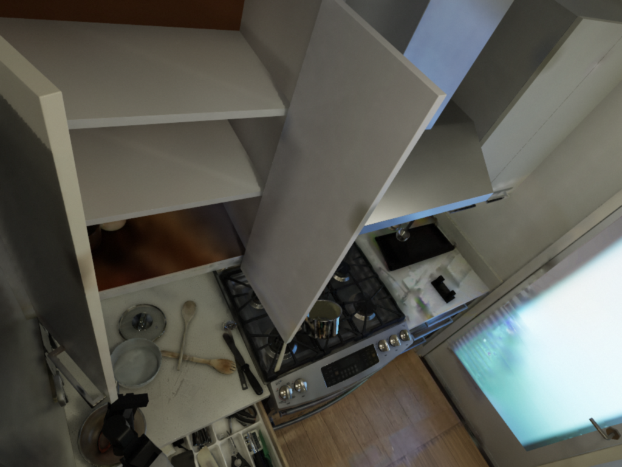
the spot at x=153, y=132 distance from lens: 1.071 metres
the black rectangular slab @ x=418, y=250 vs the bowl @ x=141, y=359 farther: The black rectangular slab
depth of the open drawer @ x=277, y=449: 1.551 metres
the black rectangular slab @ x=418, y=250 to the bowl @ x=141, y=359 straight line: 1.547 metres
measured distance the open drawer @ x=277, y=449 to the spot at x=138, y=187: 1.155 metres
